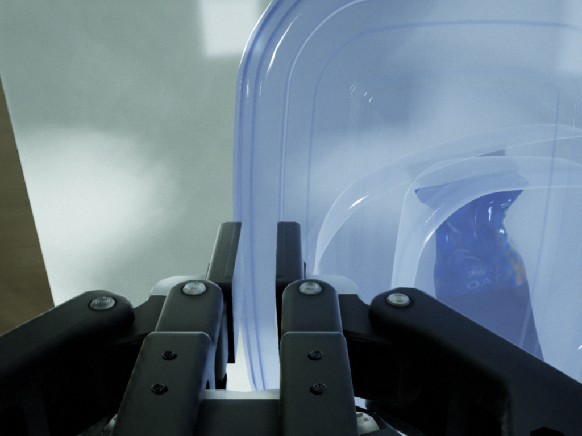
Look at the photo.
**Question:** need distance the point at (368, 356) to the point at (16, 300)
Use centimeters.
**Answer:** Around 131.3 cm

**Question:** Distance of the point at (267, 408) from the lens (centimeters)?
**Answer:** Around 11.3 cm

**Question:** How far from the camera would you say the point at (368, 356) is (centimeters)?
**Answer:** Around 13.9 cm

**Question:** What depth does the camera see the point at (343, 339) at (centimeters)?
**Answer:** Around 12.1 cm

**Question:** Give an estimate of the distance between the point at (343, 339) and the point at (267, 408). Use centimeters.
**Answer:** Around 1.8 cm

**Question:** So how far away from us is the point at (210, 184) in this picture (centimeters)?
**Answer:** Around 28.9 cm

